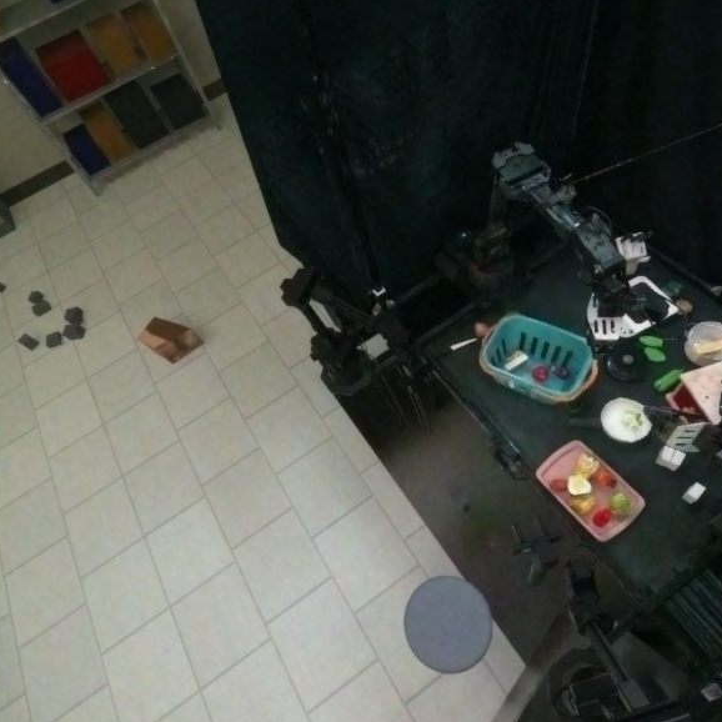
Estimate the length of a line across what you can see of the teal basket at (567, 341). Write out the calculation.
Actual span: about 28.9 cm
Edge pixels: (483, 338), (593, 382)
Span in the image = sqrt((593 - 483)^2 + (382 - 338)^2) = 118 px
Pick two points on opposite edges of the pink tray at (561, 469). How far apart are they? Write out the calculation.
Actual span: about 15.0 cm
Edge pixels: (569, 510), (611, 468)
Span in the image = sqrt((611 - 569)^2 + (510 - 468)^2) = 59 px
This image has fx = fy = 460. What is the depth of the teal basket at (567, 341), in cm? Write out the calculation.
Distance from the camera = focal length * actual span / span in the image = 460 * 28.9 / 118 = 112.7 cm
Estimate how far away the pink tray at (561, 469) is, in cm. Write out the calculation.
Distance from the camera = focal length * actual span / span in the image = 460 * 15.0 / 59 = 116.9 cm
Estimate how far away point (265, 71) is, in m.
0.83
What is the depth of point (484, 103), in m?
1.17
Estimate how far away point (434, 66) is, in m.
0.99
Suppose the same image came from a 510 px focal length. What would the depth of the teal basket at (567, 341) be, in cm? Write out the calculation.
Distance from the camera = focal length * actual span / span in the image = 510 * 28.9 / 118 = 124.9 cm
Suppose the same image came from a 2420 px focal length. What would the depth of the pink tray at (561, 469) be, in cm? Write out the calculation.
Distance from the camera = focal length * actual span / span in the image = 2420 * 15.0 / 59 = 615.3 cm
